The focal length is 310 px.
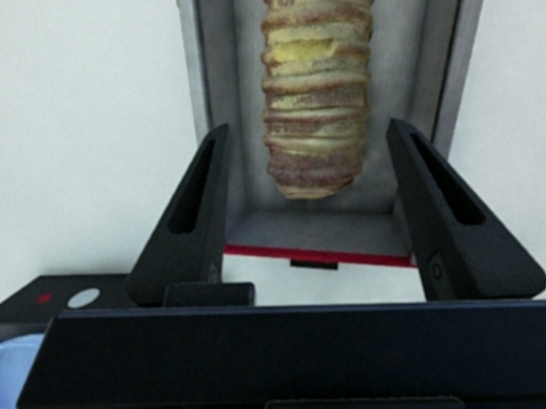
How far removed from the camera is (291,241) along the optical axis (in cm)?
20.6

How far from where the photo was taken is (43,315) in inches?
10.71

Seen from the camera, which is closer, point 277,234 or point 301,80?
point 301,80

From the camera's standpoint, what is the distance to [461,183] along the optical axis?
8.8 cm

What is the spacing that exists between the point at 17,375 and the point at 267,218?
27.3cm

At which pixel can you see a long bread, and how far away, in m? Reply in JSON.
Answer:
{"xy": [325, 144], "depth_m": 0.191}

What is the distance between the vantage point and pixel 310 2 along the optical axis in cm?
16.7

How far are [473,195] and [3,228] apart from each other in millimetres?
419

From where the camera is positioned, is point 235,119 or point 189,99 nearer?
point 235,119

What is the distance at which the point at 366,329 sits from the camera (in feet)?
0.163

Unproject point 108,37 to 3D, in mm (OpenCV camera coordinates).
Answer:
(-120, -121, 231)

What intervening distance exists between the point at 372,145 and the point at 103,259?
0.285 meters

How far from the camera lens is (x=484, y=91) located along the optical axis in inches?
7.86

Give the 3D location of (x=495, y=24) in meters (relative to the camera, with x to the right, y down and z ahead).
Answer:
(0.135, -0.108, 0.186)

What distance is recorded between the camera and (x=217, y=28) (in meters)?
0.178

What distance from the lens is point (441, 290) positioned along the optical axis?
8.0 centimetres

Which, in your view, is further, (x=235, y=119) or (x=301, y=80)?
(x=235, y=119)

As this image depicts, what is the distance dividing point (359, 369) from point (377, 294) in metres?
0.252
